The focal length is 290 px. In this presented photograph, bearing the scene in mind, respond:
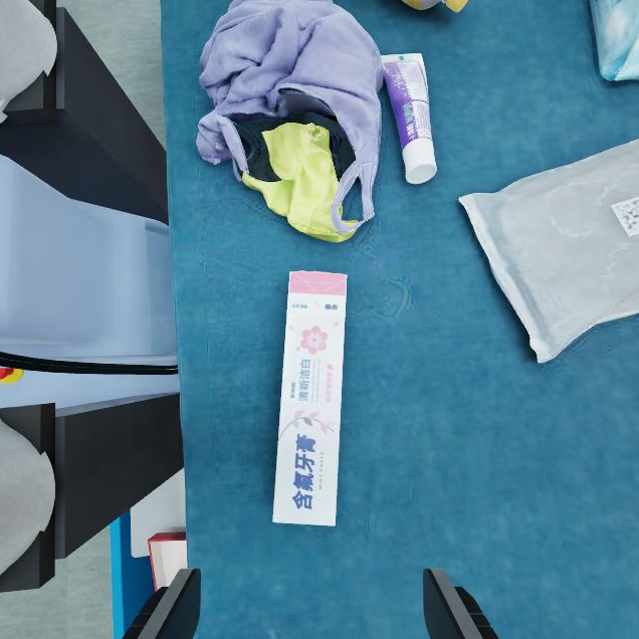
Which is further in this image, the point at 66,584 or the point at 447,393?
the point at 66,584

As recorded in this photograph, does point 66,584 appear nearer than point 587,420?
No

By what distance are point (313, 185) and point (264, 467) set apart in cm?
30.2

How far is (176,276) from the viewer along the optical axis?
1.073ft

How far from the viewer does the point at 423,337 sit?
0.318 meters

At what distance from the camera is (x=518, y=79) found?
36.9 cm

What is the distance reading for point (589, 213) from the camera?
1.007 feet

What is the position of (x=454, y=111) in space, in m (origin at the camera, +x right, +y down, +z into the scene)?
(0.161, -0.246, 0.362)

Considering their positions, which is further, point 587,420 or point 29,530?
point 587,420

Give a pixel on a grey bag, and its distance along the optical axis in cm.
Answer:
[562,282], 29.7 cm

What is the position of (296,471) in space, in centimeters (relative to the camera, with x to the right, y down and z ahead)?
(-2.0, 13.8, 25.6)

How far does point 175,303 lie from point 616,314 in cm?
45.3

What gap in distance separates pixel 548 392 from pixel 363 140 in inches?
13.14

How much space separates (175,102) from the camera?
36.1 cm

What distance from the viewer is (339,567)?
280mm

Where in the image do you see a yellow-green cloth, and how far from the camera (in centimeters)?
[314,166], 32.0 centimeters

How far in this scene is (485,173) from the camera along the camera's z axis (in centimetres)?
34.9

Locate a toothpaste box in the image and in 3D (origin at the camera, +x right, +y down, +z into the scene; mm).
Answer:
(309, 397), at (-8, 73, 267)

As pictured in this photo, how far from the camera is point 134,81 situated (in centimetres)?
117.4

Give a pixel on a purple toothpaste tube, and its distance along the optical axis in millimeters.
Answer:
(417, 120), 324 millimeters

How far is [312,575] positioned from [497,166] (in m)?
0.486
